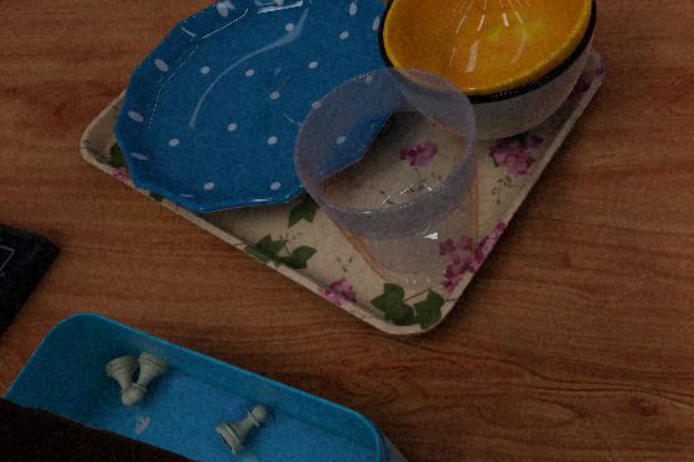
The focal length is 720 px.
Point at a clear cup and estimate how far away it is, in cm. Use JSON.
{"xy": [418, 122], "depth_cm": 36.5}
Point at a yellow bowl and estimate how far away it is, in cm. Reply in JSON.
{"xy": [491, 10], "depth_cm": 42.7}
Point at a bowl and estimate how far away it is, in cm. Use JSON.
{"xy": [503, 112], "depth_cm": 36.0}
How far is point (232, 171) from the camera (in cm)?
44.3
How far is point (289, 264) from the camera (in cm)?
40.5
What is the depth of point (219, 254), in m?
0.43
